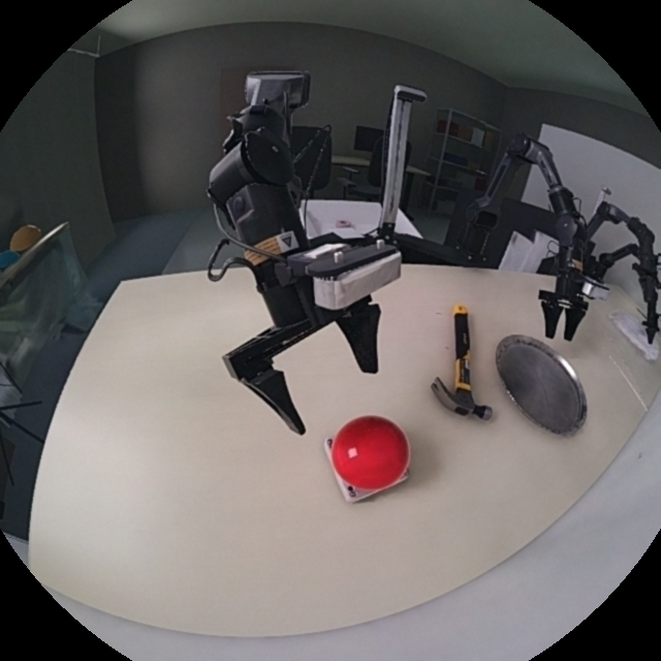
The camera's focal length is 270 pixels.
distance camera the hammer at (x=453, y=404)
In centimetres, please. Reply in plain English.
Answer:
Estimated at 35.8 cm.
How far back from the red button at (x=371, y=465) is the point at (x=512, y=364) along the optical axis in centimetres? Reply in plain English.
Answer:
I'd say 21.4 cm.
Ranking the silver metal plate at (x=527, y=357) and the white cloth at (x=625, y=324) by distance from the camera, which comes out farther? Reply in plain English.
Answer:
The more distant is the white cloth.
Which of the point at (x=421, y=392) or the point at (x=428, y=437) is the shorter distance from the camera? Reply in plain English.
Answer:
Going with the point at (x=428, y=437).
How far is the point at (x=427, y=328) from me, looking through this camera in centimetres? Reply in plain English.
Answer:
The depth is 51.0 cm.
